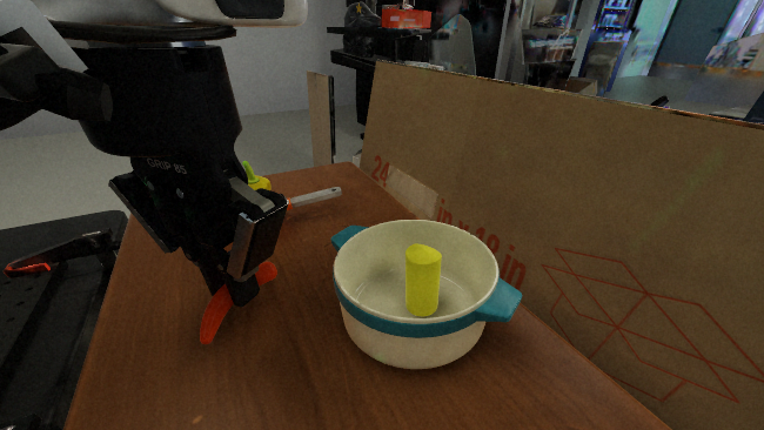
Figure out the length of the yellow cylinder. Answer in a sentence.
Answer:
I'd guess 60 mm.
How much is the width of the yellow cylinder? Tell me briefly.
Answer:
Best guess: 26 mm.
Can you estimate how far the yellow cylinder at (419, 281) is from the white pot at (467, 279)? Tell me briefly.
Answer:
Close to 64 mm.
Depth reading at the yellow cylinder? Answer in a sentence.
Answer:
Its depth is about 235 mm.
